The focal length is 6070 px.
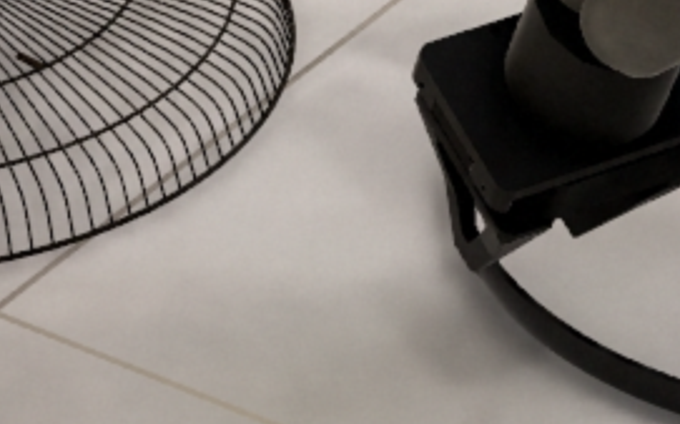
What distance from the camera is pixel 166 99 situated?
226.4 centimetres

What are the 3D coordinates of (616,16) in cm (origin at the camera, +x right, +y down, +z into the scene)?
(9.2, -6.5, 202.0)

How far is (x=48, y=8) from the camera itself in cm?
228.7

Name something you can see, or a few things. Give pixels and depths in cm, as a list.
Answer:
- black ring (533,319): 217.0 cm

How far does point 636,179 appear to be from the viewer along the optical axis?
6.867 ft

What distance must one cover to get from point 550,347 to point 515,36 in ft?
0.479

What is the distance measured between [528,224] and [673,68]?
80mm

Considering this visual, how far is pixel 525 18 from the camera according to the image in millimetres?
2055

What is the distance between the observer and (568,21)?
80.32 inches

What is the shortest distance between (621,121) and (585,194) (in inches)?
1.38

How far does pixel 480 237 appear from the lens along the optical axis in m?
2.126

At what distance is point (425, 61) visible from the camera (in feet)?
6.808

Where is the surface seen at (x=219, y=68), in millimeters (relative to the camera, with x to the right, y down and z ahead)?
(-45, -54, 2285)

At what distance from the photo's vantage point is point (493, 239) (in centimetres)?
209.7
